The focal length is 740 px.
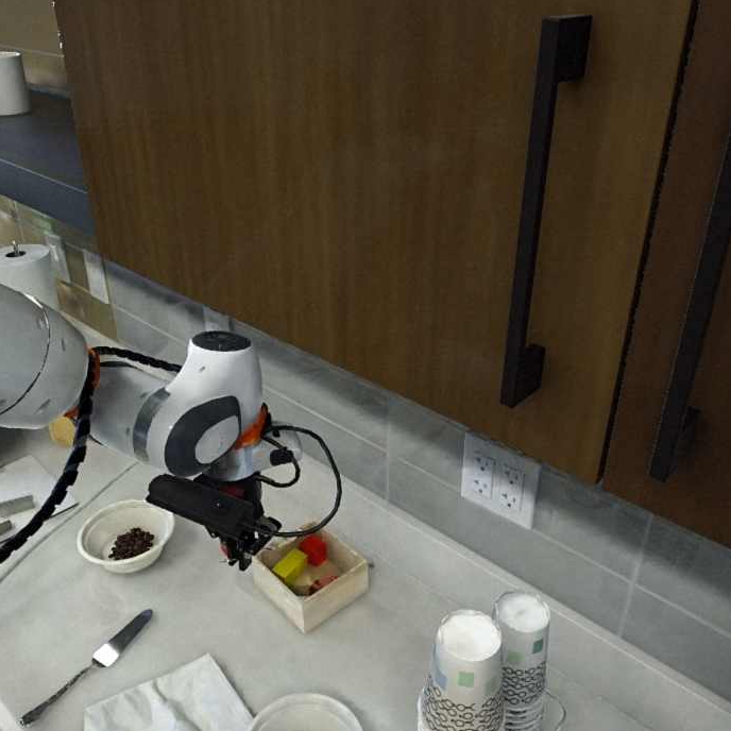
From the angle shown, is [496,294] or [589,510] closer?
[496,294]

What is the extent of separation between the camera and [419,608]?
3.832 ft

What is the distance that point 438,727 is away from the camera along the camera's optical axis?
0.73 meters

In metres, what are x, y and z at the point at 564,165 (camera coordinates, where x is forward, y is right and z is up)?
(0.410, 0.110, 0.111)

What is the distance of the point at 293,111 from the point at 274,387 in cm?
82.9

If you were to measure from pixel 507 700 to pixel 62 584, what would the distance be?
2.462ft

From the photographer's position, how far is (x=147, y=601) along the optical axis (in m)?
1.17

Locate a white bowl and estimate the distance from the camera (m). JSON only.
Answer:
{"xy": [137, 509], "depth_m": 1.301}

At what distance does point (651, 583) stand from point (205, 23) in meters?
0.80

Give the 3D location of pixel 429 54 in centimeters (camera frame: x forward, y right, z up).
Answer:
(44.1, 3.8, 18.6)

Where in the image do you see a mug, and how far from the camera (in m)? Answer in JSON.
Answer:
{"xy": [7, 79], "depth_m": 1.224}

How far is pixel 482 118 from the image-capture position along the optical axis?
0.43m

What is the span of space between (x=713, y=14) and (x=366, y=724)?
3.058ft

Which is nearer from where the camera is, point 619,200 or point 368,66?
point 619,200

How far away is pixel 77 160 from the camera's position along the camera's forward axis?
99.1 cm

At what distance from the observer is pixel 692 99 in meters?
0.35

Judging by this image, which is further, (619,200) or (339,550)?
(339,550)

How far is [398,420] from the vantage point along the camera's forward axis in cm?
112.8

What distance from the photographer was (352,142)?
508mm
